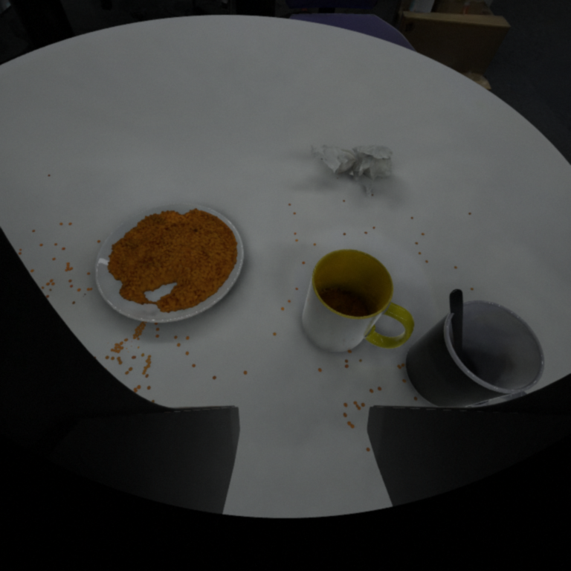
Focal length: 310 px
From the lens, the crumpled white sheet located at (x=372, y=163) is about 0.515 m away.
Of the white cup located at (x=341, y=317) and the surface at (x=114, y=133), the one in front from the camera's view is the white cup located at (x=341, y=317).
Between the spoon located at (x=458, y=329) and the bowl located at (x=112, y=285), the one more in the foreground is the spoon.
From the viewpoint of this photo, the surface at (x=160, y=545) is 0.015 m away.
